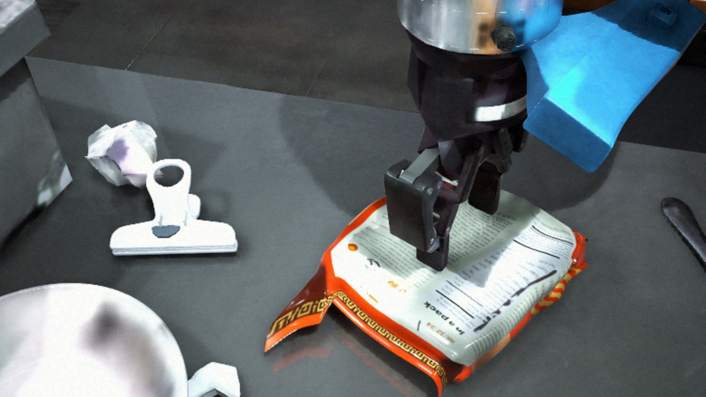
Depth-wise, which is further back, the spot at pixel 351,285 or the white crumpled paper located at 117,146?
The white crumpled paper located at 117,146
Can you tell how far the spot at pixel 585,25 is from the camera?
37.7 cm
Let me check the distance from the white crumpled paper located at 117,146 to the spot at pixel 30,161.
7.0 cm
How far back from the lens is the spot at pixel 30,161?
59.1 cm
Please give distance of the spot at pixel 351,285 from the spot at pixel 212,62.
190.1 cm
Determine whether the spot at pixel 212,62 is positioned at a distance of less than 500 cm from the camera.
Yes
